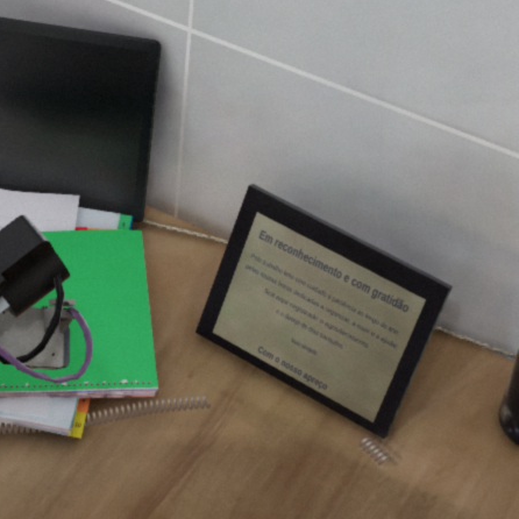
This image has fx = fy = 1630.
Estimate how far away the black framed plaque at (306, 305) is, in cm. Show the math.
Actual size ≈ 23.4 cm
Endpoints: (221, 261), (419, 363)
Apparent size = sqrt((419 - 221)^2 + (363 - 261)^2) = 223 px
Depth = focal length * actual size / apparent size = 1630 * 23.4 / 223 = 171.0 cm
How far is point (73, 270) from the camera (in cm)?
178.4
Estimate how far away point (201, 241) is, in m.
1.873
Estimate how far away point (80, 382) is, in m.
1.691
